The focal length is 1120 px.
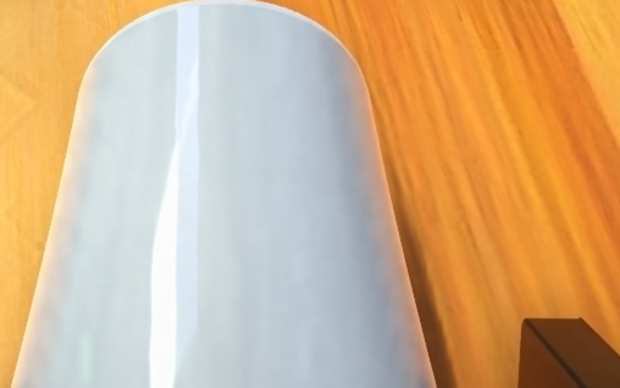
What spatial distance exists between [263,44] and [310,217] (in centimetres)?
2.7

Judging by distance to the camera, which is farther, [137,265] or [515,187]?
[515,187]

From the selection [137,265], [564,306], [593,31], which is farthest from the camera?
[593,31]

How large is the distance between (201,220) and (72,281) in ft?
0.05

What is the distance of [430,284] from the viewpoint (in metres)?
0.15

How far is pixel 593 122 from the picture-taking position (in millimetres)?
175

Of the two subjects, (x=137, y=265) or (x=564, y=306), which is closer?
(x=137, y=265)

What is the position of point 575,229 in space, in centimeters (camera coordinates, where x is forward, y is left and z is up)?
(16.2, -3.8, -0.5)

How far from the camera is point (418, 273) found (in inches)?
6.15

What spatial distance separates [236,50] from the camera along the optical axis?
4.96 inches

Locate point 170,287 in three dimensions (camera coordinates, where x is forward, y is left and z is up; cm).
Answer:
(10.1, 1.3, -0.8)

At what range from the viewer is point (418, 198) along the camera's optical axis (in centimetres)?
16.4

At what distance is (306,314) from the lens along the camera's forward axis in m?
0.10

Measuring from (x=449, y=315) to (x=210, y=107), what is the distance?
0.169 ft

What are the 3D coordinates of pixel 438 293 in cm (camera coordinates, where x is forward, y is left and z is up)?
(15.4, -1.8, -1.4)

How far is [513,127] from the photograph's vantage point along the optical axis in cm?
17.3

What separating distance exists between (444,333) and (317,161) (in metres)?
0.04

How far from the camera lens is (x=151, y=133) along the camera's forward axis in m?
0.12

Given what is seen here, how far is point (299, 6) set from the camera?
18.8 cm

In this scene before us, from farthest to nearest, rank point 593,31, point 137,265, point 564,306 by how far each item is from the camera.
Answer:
point 593,31
point 564,306
point 137,265
